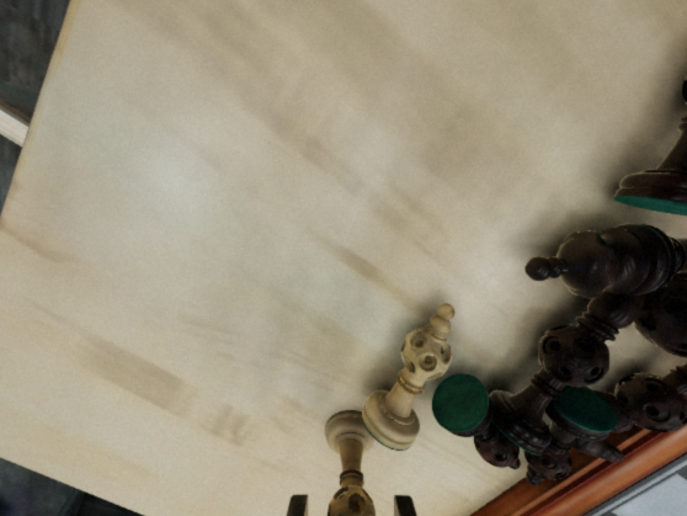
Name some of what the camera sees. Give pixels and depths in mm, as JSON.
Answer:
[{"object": "dark chessman", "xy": [563, 365], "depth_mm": 120}, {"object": "dark pawn", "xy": [650, 189], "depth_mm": 97}]

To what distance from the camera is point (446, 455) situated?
0.17 m

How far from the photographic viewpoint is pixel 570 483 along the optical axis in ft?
0.51

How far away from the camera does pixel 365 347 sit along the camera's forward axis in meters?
0.14

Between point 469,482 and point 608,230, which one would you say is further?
point 469,482

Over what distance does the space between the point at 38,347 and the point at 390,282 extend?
18.1cm

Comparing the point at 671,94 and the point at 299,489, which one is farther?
the point at 299,489

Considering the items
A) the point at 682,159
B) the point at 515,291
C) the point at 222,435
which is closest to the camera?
the point at 682,159

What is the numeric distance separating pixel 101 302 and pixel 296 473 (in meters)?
0.15

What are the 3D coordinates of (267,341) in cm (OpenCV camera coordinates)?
(-3.7, 4.2, 14.4)

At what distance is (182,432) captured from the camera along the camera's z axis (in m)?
0.17

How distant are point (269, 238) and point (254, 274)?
0.062ft

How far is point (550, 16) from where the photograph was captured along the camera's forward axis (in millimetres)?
98

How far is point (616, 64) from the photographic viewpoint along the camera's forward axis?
0.334ft

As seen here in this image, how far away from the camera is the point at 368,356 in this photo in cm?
14.6

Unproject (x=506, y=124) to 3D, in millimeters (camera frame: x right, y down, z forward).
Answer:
(62, -50, 109)

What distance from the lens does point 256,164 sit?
116mm

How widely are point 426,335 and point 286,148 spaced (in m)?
0.10
